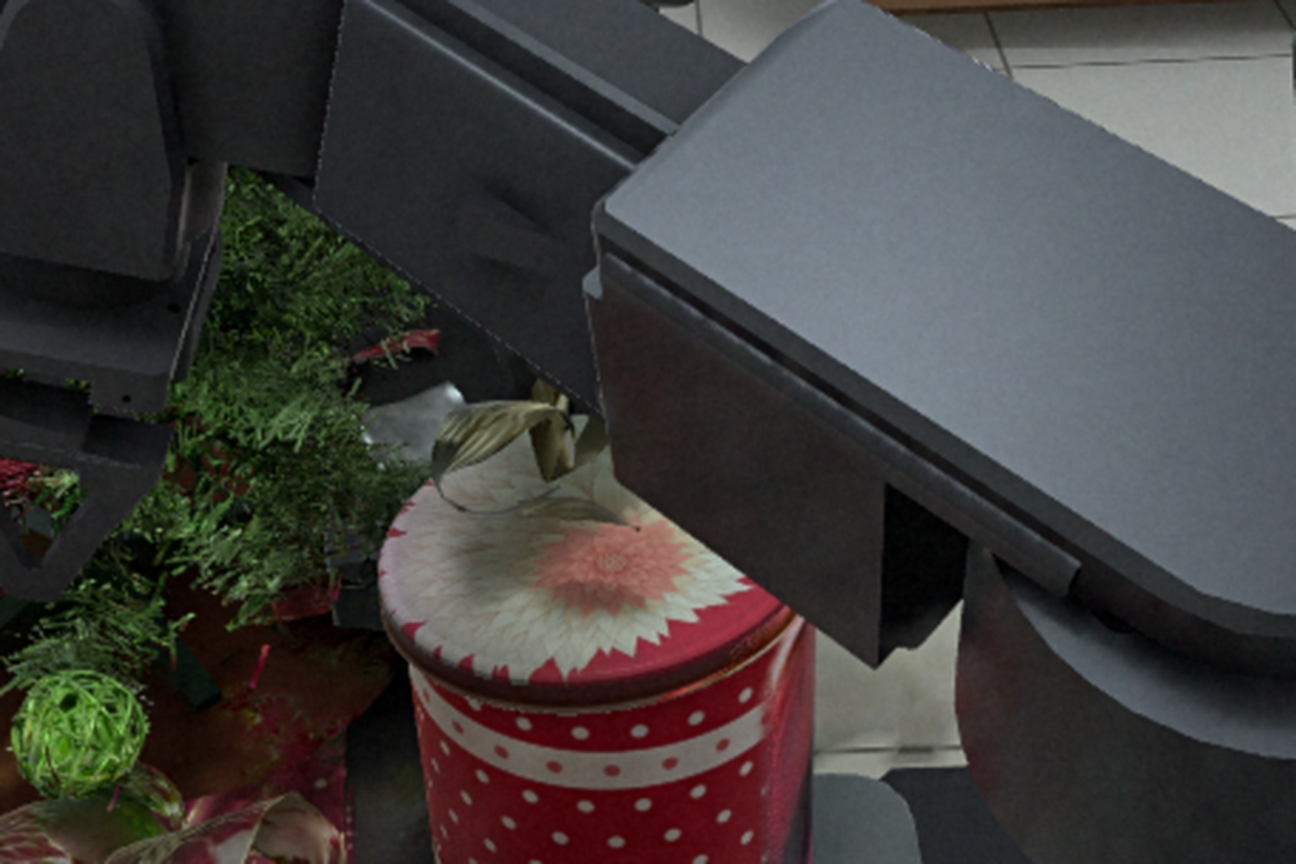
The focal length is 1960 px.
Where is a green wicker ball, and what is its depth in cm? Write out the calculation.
Location: (55, 731)
Edge pixels: (34, 784), (118, 682)
Size in pixels = sqrt((118 - 34)**2 + (784 - 682)**2) = 132 px
True size ~ 4.8 cm
Distance = focal length * true size / size in pixels = 1960 * 4.8 / 132 = 71.3 cm
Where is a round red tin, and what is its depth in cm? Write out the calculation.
Location: (646, 834)
Edge pixels: (434, 854), (812, 807)
Size in pixels = sqrt((812 - 434)**2 + (854 - 807)**2) = 381 px
True size ~ 14.6 cm
Distance = focal length * true size / size in pixels = 1960 * 14.6 / 381 = 75.1 cm
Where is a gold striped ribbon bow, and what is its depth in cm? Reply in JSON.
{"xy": [478, 427], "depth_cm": 68.2}
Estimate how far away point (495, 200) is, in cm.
43.8
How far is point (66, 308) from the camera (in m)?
0.52
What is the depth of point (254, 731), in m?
0.87
